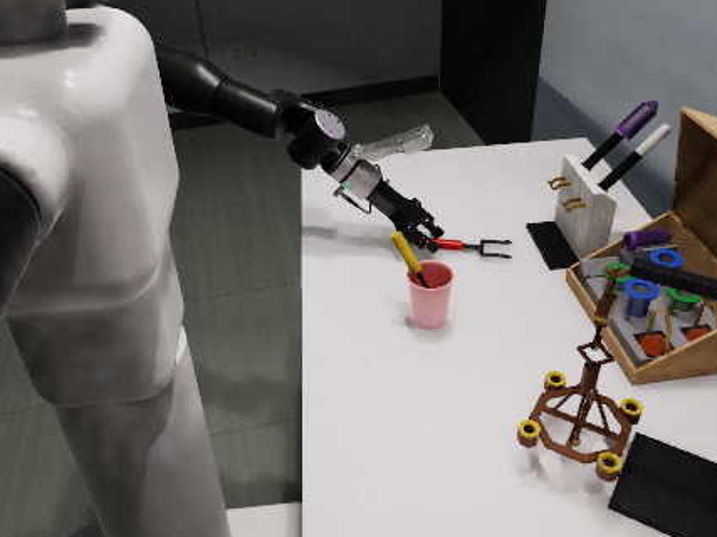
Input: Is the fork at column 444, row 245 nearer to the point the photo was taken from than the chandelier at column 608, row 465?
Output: Nope
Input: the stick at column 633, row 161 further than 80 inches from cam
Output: Nope
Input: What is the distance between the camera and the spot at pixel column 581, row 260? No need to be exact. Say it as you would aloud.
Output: Forty-one inches
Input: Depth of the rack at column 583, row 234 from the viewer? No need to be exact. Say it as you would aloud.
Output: Forty-two inches
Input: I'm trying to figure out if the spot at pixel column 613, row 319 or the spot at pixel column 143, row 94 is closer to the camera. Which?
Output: The spot at pixel column 143, row 94
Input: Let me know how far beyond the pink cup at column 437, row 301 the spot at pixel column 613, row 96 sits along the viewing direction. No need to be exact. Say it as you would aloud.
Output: Twenty-two inches
